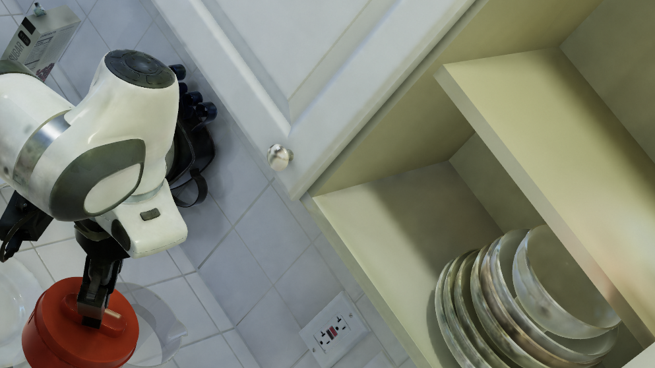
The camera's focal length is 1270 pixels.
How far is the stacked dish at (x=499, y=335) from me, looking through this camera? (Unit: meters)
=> approx. 1.36 m
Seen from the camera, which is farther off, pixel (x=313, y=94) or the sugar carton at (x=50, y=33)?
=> the sugar carton at (x=50, y=33)
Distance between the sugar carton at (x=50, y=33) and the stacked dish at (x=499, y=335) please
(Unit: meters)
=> approx. 0.92 m
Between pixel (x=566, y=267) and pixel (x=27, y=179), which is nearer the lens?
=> pixel (x=27, y=179)
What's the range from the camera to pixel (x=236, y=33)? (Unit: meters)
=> approx. 1.48 m
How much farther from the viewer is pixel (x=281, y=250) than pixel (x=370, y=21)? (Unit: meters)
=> approx. 0.54 m
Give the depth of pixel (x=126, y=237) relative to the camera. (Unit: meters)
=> approx. 1.24 m
